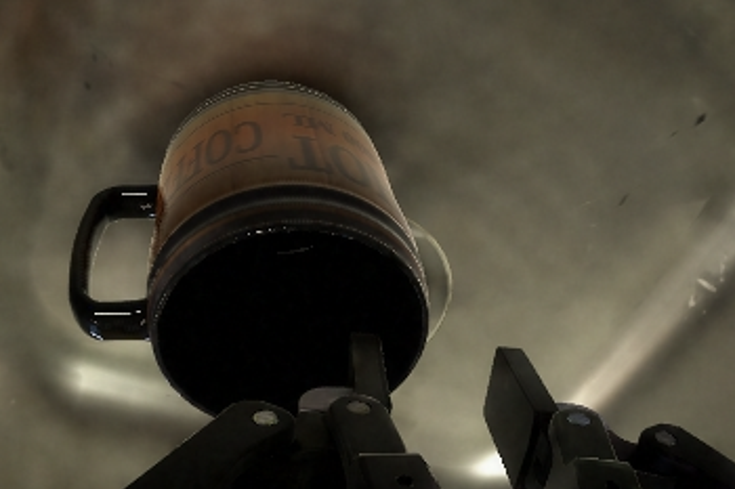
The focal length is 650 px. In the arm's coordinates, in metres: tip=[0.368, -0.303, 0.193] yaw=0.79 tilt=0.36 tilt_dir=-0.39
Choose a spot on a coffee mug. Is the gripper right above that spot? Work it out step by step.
Coffee mug: at (248, 162)
Spot straight below the gripper: (358, 156)
Error right in the image: about -0.048 m
Error up in the image: about 0.031 m
Image right, in the arm's axes = (cos(yaw), sin(yaw)) = (cos(0.79), sin(0.79)) = (0.704, 0.710)
Image up, in the arm's axes = (-sin(yaw), cos(yaw)) = (-0.710, 0.704)
Move = error right * image right + error up * image up = -0.048 * (0.704, 0.710) + 0.031 * (-0.710, 0.704) = (-0.056, -0.012) m
Target = tip + move = (0.368, -0.303) + (-0.056, -0.012) = (0.312, -0.315) m
Distance to move = sqrt((-0.056)^2 + (-0.012)^2) = 0.057 m
Lined up (within 0.02 m)? 0.057 >= 0.02, so no
